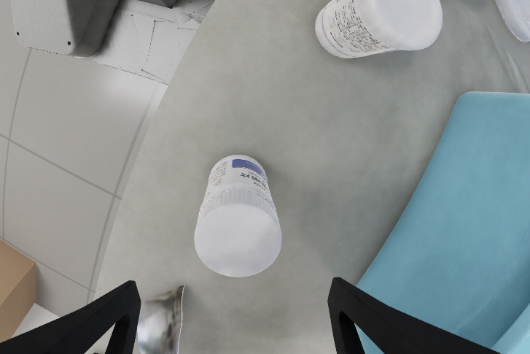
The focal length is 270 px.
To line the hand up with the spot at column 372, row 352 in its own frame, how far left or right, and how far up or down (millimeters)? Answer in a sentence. It's 114mm right and 109mm down.
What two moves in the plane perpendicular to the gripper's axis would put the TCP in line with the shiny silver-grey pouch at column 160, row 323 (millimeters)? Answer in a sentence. Move the gripper 80mm left and 140mm down.
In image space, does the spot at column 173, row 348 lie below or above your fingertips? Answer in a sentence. In the image, the spot at column 173, row 348 is below the fingertips.
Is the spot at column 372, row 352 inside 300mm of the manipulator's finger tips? yes
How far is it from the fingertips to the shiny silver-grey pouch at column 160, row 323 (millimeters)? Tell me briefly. 189mm, roughly.
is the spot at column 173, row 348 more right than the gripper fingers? no
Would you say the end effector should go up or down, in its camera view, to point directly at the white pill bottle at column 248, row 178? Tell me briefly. Up.
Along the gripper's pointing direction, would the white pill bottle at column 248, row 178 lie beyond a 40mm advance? yes
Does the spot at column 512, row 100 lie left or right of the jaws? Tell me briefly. Confirmed: right.
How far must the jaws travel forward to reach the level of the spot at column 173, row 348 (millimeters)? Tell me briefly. Approximately 72mm.
